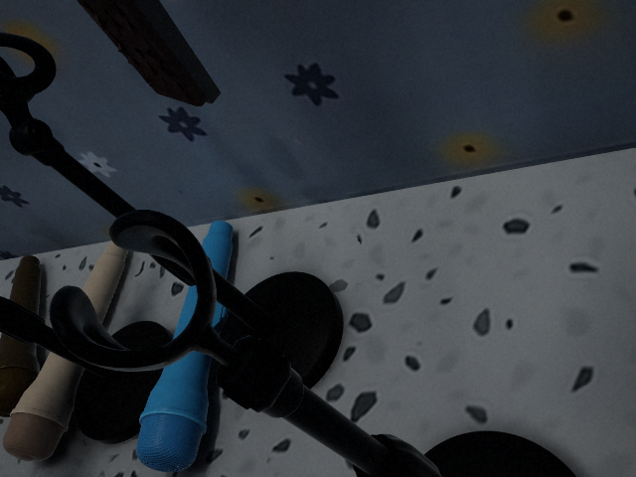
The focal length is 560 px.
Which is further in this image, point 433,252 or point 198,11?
point 433,252

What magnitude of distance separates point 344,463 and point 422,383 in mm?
74

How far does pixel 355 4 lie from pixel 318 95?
0.272 ft

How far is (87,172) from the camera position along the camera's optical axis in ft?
1.027

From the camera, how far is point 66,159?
30.2 cm

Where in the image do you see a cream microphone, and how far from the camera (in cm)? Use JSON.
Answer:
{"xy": [35, 428], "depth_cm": 48.8}

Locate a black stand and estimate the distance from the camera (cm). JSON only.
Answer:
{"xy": [488, 453], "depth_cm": 31.4}

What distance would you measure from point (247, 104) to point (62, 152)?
181 millimetres

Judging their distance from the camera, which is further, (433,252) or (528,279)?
(433,252)

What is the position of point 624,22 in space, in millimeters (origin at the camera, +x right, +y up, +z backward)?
(179, 126, -329)

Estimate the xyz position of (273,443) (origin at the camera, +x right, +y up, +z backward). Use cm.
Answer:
(-3.2, -14.8, -40.7)

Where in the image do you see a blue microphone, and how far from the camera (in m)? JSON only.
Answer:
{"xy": [160, 434], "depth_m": 0.403}

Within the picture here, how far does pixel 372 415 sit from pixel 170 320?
0.798 ft

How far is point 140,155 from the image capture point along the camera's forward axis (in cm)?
53.3

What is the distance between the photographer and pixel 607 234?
37.0 cm

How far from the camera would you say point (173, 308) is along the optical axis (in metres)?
0.549

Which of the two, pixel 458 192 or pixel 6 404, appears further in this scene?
pixel 6 404

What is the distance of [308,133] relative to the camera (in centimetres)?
46.1

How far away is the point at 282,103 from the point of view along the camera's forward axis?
1.443 feet

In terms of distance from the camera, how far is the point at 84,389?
51.8cm
